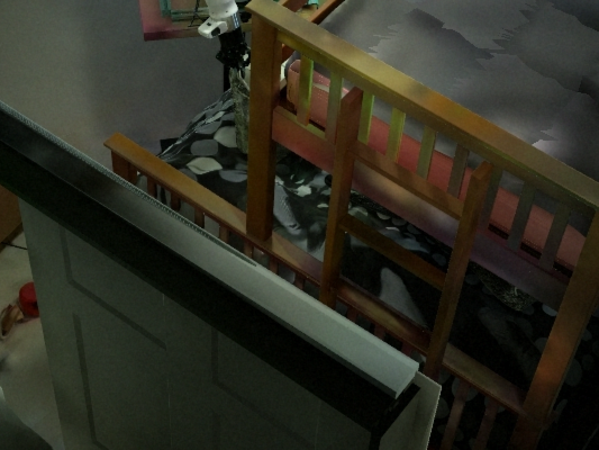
nearer to lens (the surface at x=529, y=11 / the surface at x=211, y=169): surface at x=529, y=11
the surface at x=455, y=151 depth beyond the surface at x=290, y=326 (feet): 2.4
the surface at x=55, y=205 depth (feet): 8.1
the surface at x=202, y=118 rearward offset from the surface at x=364, y=424 (feet): 7.5
